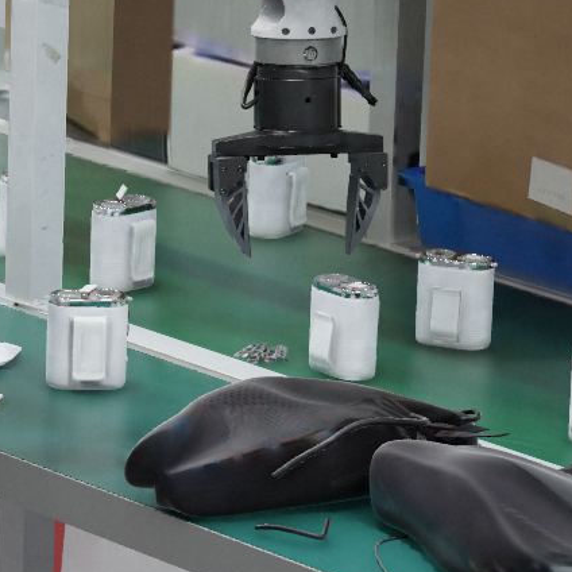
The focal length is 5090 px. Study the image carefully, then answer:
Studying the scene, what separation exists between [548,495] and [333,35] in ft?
2.091

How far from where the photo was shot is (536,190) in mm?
4658

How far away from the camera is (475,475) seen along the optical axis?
152.84 inches

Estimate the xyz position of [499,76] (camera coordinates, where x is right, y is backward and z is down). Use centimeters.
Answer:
(19.6, -467.9, -19.3)

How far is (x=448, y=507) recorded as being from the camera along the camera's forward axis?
12.760ft

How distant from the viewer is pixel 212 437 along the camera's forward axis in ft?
13.185

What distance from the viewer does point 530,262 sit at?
15.619ft

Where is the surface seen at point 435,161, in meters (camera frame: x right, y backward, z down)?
(0.139, -4.764, -0.117)

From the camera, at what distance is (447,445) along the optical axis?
3.996 meters

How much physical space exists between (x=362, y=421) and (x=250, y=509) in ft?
0.368

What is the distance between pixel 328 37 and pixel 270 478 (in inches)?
20.14

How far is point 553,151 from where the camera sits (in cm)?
463.5

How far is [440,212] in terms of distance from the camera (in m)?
4.840
